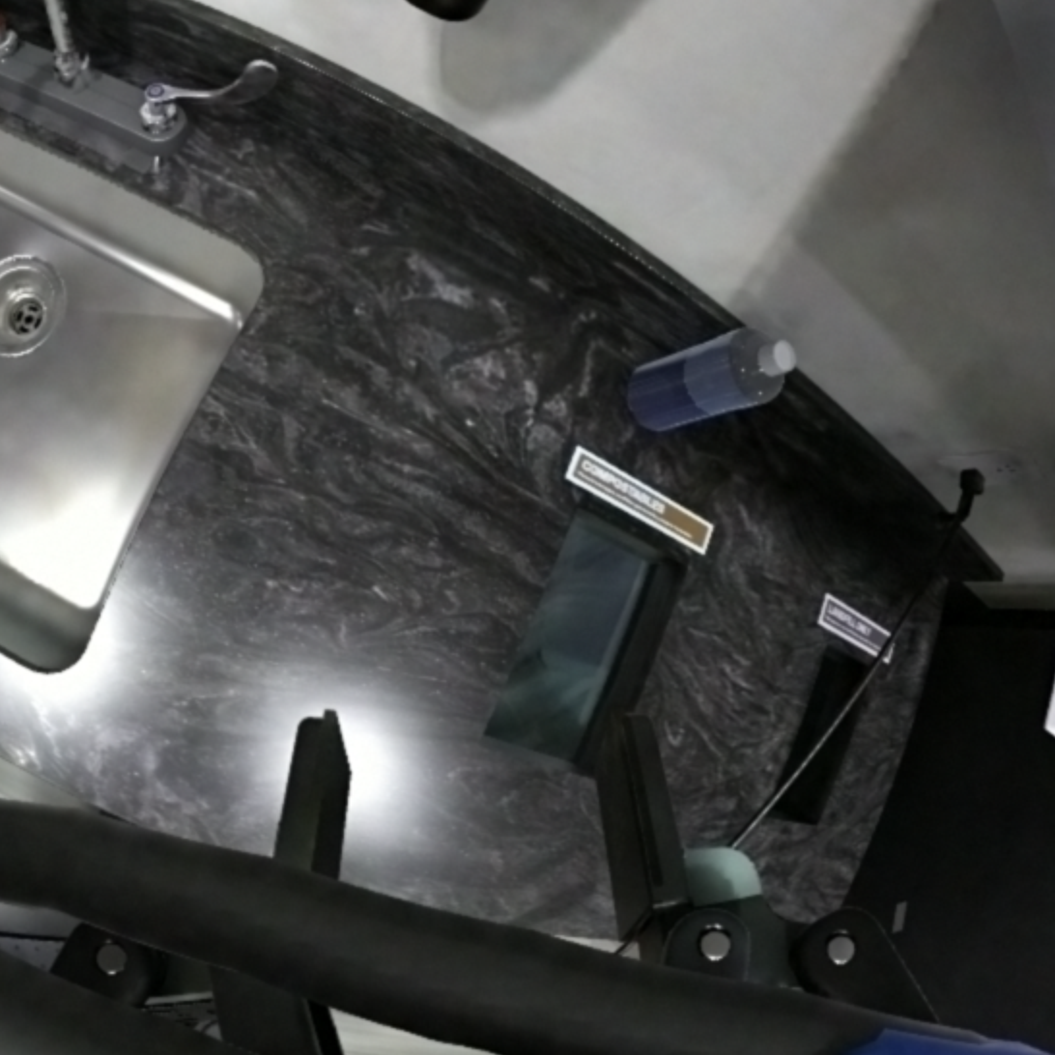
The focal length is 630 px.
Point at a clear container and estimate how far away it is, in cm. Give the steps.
Pixel: (706, 389)
Edges: (692, 347), (714, 415)
Size in pixels = sqrt((714 - 692)**2 + (415 - 347)**2) = 71 px
Actual size ~ 6.1 cm
Depth = focal length * actual size / size in pixels = 630 * 6.1 / 71 = 54.1 cm
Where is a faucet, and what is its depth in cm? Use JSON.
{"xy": [60, 16], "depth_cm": 33.7}
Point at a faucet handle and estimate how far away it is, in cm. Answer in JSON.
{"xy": [254, 82], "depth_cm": 41.8}
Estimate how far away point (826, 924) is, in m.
0.061
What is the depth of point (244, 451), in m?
0.476
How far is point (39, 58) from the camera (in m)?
0.414
